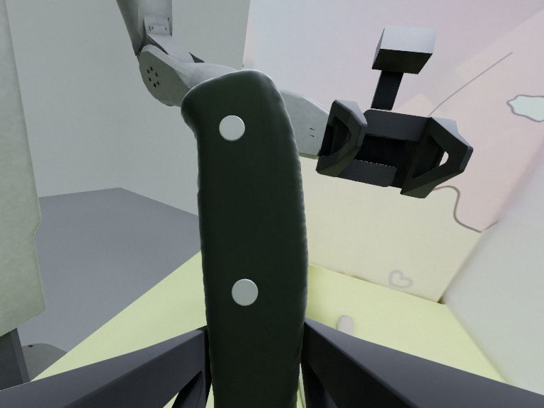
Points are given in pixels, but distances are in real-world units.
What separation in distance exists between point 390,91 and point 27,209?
1.358ft

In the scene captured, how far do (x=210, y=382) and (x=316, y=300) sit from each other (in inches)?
16.29

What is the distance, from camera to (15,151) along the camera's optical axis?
0.21 m

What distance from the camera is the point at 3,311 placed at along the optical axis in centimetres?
22.7

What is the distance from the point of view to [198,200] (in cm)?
6.0

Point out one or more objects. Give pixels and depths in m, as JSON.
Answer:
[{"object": "dark handled chef knife", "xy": [268, 211], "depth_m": 0.056}]

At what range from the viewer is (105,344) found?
277mm

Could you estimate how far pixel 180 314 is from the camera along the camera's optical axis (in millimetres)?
341

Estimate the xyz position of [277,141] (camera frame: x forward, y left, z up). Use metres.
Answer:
(0.057, -0.002, 0.018)

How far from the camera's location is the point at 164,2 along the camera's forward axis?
0.39 metres

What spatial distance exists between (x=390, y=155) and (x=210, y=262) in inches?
8.34

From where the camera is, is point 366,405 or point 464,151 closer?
point 366,405

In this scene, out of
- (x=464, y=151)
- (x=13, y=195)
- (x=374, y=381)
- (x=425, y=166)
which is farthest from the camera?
(x=13, y=195)

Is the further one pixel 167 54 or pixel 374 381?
pixel 167 54

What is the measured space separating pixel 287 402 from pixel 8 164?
1.065 feet

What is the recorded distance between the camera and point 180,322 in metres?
0.33

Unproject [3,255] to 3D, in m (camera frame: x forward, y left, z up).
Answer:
(0.216, 0.290, -0.055)

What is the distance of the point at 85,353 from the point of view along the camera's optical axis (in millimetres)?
263
